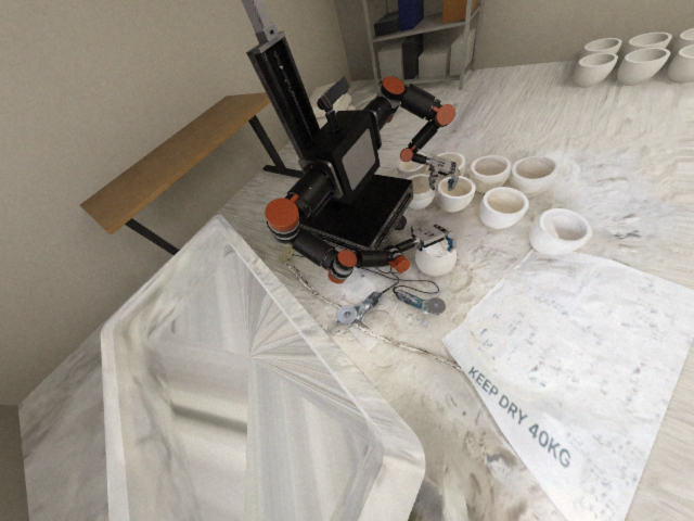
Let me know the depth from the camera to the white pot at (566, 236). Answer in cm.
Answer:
Somewhere near 120.6 cm.
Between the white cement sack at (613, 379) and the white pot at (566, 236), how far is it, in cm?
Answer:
approx 68.2 cm
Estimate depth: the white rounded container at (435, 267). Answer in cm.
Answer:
The camera is 127.0 cm from the white rounded container at (435, 267).
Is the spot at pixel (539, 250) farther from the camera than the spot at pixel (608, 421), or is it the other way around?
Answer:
The spot at pixel (539, 250), by depth.
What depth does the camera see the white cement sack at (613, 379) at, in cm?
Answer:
Somewhere near 89.9 cm.
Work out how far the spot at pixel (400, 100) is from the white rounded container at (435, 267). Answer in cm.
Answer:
roughly 89.0 cm
